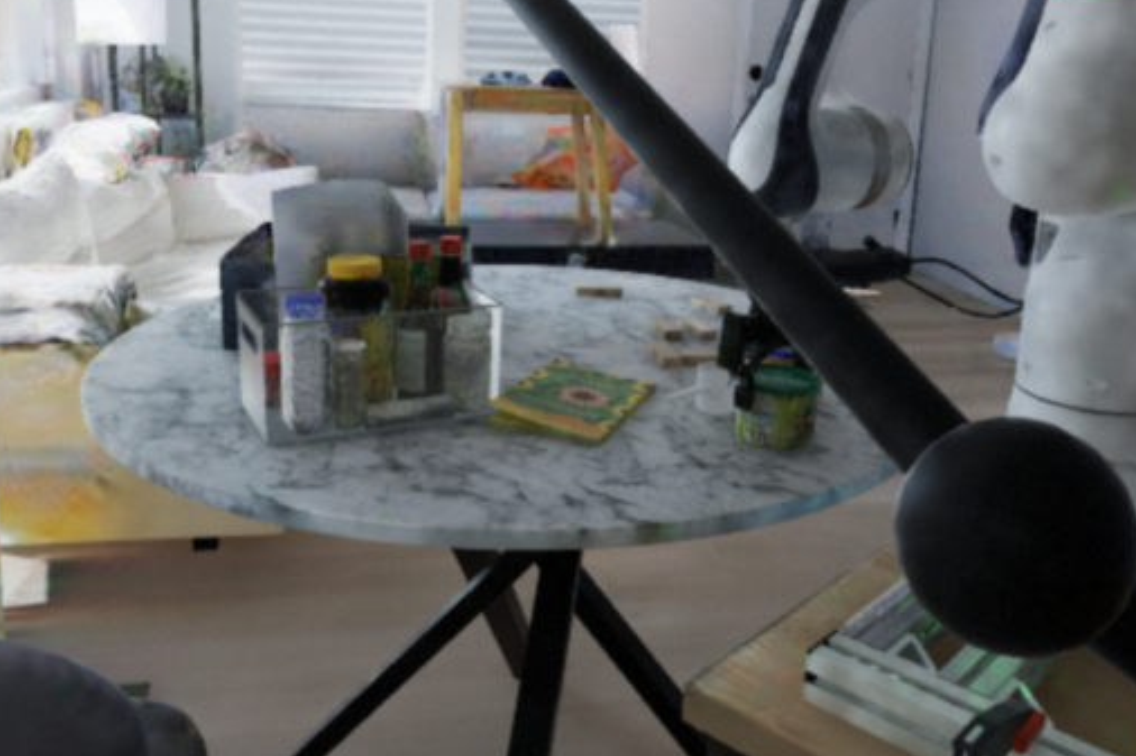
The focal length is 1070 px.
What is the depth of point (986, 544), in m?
0.231
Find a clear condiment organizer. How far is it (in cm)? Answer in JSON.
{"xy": [371, 389], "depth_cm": 107.9}
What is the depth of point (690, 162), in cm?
36.0
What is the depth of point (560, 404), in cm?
115.7
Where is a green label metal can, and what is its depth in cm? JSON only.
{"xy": [782, 418], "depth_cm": 108.6}
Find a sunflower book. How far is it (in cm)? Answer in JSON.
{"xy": [564, 393], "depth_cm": 119.0}
